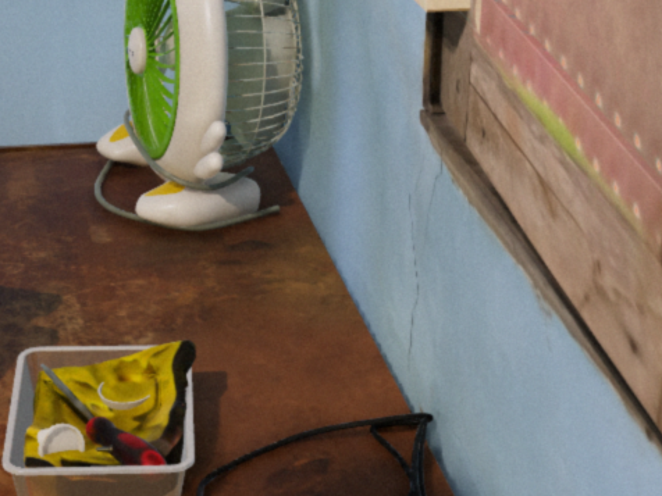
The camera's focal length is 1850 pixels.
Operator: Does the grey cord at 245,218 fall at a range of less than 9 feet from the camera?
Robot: Yes
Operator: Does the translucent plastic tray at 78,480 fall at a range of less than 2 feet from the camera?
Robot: No
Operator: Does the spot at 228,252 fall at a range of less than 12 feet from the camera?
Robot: Yes
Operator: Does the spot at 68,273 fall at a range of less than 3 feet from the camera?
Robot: No
